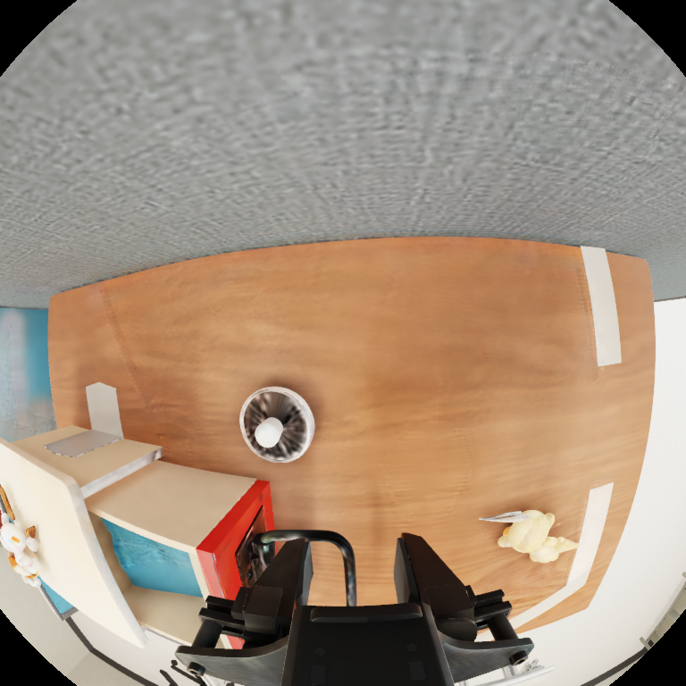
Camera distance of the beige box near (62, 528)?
100 mm

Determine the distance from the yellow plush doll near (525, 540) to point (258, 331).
235 mm

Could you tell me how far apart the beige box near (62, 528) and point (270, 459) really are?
153 mm

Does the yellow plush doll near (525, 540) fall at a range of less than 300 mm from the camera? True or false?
true

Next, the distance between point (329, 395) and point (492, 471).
126 mm

